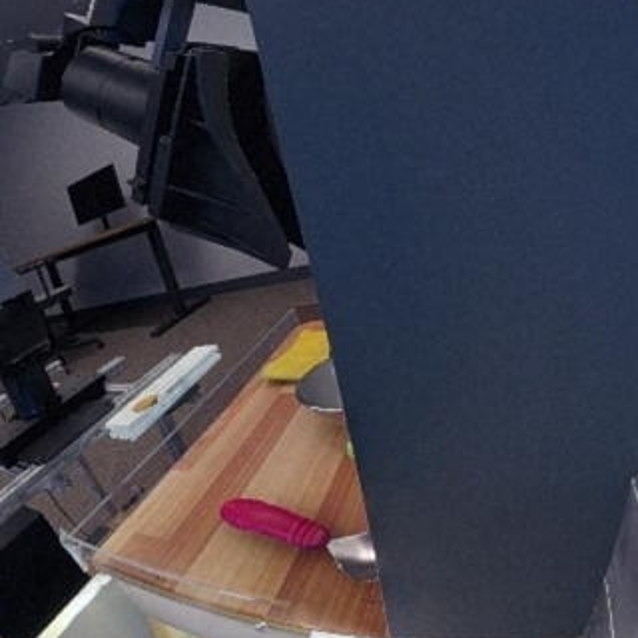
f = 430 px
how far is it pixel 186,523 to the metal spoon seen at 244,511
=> 5.0 centimetres.
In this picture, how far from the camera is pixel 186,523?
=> 25.4 centimetres.
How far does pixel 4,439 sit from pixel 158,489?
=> 25.0 centimetres.
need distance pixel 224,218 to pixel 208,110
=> 6.2 centimetres.
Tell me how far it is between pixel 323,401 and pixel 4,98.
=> 36.3 centimetres.
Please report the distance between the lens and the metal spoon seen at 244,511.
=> 23.7 centimetres.
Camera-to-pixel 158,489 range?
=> 29.5 centimetres.
